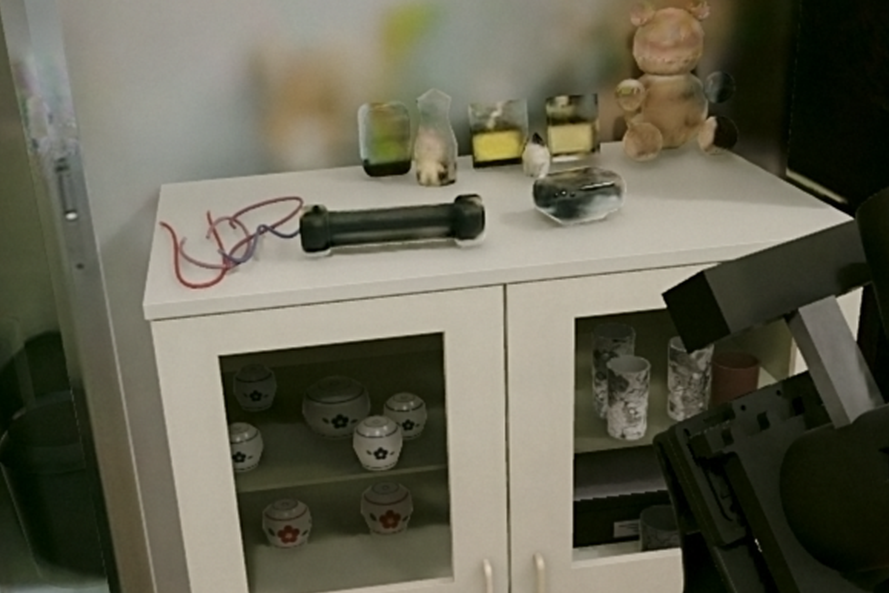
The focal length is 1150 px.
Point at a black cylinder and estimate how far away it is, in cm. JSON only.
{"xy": [429, 225], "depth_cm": 131.4}
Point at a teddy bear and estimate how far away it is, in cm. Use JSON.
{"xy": [670, 46], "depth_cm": 159.2}
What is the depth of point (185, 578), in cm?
198.7
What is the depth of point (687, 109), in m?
1.619
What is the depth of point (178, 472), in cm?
131.8
